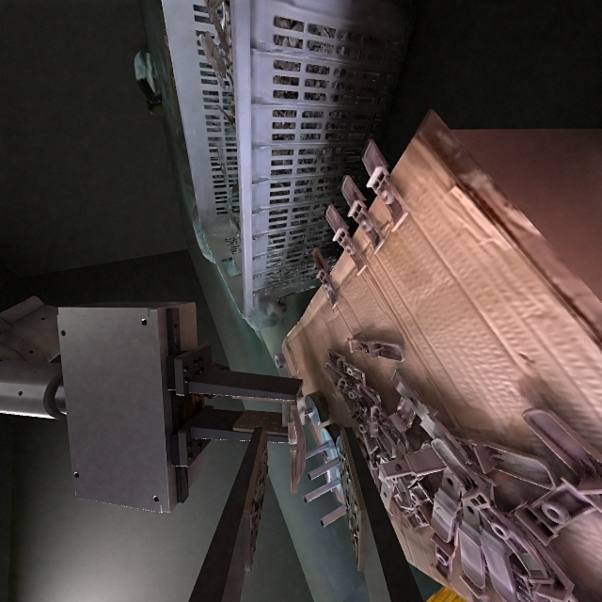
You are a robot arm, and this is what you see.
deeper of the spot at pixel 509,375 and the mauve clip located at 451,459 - the mauve clip located at 451,459
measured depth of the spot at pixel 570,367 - 15 centimeters
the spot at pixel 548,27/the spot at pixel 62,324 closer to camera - the spot at pixel 62,324
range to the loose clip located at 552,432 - 16 centimeters
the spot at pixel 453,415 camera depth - 24 centimeters
